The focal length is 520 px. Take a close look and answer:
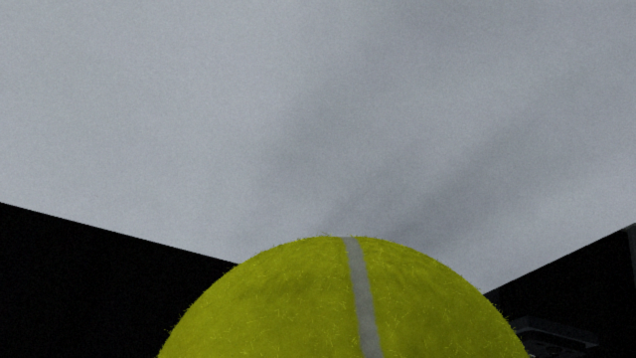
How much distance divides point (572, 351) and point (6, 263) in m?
1.242

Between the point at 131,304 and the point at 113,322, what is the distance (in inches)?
2.33

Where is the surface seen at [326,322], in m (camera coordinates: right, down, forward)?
(0.001, 0.018, 0.064)

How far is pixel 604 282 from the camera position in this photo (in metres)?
1.570

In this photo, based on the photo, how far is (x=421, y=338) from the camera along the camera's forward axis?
0.064m

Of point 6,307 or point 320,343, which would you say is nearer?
point 320,343

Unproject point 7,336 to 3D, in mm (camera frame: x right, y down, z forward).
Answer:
(-703, 357, 1171)

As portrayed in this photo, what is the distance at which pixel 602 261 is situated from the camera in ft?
5.281

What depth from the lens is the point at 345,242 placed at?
0.270 ft

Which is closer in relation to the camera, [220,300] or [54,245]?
[220,300]

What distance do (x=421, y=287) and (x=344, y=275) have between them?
0.036 ft

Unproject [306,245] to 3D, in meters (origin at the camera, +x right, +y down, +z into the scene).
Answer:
(-0.002, 0.010, 0.081)

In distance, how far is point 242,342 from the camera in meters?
0.065

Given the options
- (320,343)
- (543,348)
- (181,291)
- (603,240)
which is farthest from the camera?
(603,240)

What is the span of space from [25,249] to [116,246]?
0.217 meters

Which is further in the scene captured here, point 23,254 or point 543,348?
point 23,254

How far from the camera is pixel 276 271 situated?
0.244 ft

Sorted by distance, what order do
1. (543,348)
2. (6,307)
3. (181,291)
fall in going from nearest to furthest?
(543,348)
(6,307)
(181,291)

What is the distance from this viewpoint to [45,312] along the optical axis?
4.037 ft

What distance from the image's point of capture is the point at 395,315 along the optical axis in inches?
2.59

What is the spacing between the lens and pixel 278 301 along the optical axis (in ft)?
0.225

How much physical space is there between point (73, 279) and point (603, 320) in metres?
1.470

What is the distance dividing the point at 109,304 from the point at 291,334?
4.603 feet
